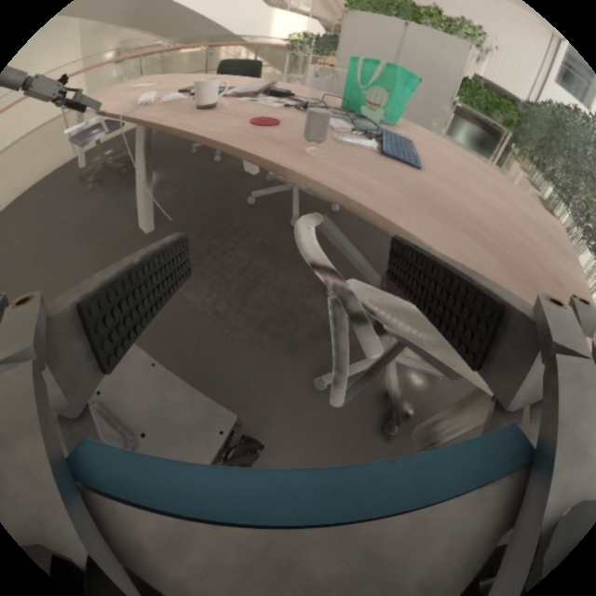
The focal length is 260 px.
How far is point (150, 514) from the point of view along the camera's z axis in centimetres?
1.2

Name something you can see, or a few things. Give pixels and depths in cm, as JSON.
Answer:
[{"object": "blue keyboard", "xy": [406, 145], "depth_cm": 64.3}, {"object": "white mug", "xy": [204, 85], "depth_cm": 60.1}, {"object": "armchair", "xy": [378, 354], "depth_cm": 33.8}, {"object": "green tote bag", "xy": [388, 81], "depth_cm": 66.0}]

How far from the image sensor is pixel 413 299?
91 millimetres

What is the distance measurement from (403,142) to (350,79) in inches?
16.43

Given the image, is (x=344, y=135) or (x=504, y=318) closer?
(x=504, y=318)

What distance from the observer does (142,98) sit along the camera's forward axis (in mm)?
753

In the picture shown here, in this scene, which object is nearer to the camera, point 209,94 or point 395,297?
point 395,297

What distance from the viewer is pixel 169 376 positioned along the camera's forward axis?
1.987 ft

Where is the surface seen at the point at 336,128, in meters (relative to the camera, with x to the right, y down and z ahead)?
(0.113, -0.496, 0.637)

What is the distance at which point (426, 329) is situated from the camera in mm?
435

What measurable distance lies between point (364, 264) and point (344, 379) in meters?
0.324

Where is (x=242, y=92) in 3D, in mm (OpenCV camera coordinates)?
(-231, -856, 816)

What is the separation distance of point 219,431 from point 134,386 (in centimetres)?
26.6

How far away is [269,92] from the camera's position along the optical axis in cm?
85.4

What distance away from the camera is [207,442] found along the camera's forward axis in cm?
52.8

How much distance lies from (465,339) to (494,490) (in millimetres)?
57

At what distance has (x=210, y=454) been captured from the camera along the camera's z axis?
0.512 m
